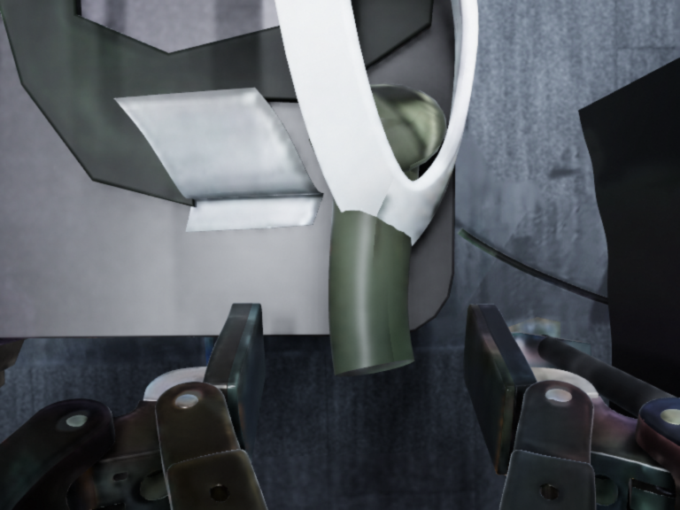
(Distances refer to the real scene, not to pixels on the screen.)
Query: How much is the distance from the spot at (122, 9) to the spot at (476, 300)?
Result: 36.1 inches
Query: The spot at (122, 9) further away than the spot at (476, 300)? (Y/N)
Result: N
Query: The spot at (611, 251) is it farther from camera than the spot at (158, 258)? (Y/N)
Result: Y
